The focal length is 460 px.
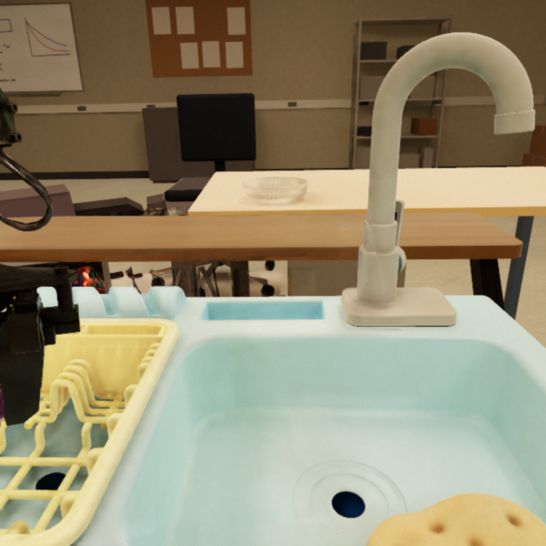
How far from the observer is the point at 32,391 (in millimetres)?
203

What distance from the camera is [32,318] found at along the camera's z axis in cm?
19.4

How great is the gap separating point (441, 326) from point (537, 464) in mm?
100

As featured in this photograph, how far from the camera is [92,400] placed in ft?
1.003

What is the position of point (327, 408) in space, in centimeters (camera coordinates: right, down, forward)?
(3.8, 9.6, 32.8)

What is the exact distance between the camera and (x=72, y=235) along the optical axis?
0.513 m

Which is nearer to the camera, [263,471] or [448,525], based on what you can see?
[448,525]

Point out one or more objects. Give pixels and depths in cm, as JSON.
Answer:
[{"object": "gray faucet", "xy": [473, 53], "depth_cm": 26.1}, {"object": "yellow dish rack", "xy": [88, 359], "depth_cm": 30.9}, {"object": "clear bowl", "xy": [290, 188], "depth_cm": 115.6}]

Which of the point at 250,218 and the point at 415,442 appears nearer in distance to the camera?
the point at 415,442

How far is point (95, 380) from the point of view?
31.0 cm

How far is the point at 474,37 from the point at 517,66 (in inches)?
1.15

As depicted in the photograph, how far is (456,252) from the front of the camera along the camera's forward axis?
0.456 m

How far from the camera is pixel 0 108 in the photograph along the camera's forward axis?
0.186 metres

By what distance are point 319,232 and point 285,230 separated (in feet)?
0.125

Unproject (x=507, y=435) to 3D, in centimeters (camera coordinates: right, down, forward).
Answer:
(14.6, 10.2, 29.0)

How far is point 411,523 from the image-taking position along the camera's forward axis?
206 millimetres

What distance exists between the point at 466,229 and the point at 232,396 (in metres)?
0.330

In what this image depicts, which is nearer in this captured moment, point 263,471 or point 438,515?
point 438,515
